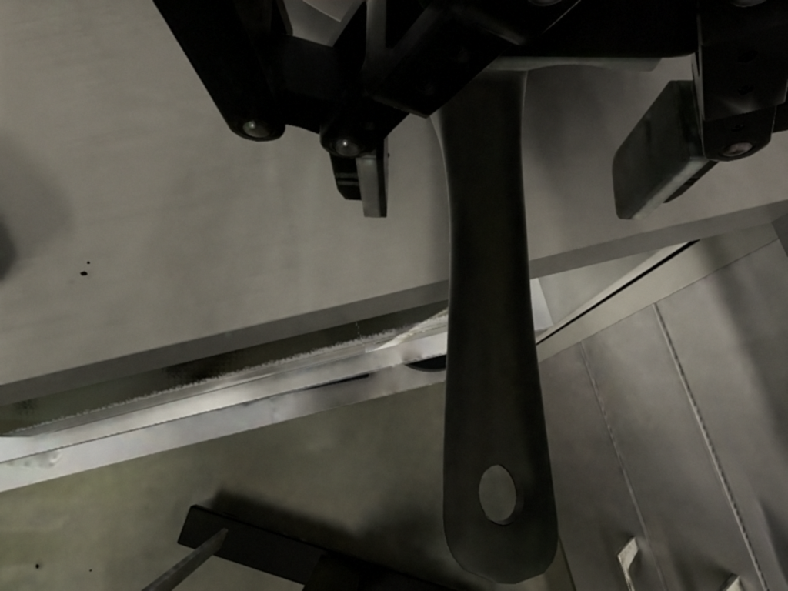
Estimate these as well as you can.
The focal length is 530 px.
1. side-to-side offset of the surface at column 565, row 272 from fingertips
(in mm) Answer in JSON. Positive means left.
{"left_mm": -159}
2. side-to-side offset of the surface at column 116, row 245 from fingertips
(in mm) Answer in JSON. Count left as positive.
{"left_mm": 159}
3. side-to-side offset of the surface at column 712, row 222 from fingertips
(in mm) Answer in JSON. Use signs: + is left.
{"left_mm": -124}
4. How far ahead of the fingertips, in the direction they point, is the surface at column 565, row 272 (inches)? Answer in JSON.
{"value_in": 16.0}
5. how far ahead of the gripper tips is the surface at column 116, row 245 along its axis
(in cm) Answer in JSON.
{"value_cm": 7.5}
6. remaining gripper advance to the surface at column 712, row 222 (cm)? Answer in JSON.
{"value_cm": 8.8}
